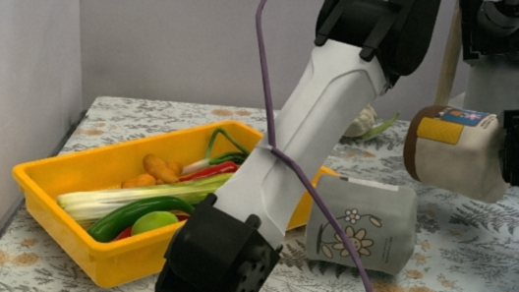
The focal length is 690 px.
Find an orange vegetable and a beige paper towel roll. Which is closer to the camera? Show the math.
Orange vegetable: pixel (163, 176), depth ≈ 95.8 cm
Beige paper towel roll: pixel (468, 159), depth ≈ 85.4 cm
Comparison: 85.4 < 95.8
Answer: beige paper towel roll
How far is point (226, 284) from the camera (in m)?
0.583
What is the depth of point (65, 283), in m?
0.787
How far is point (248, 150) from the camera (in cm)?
107.4
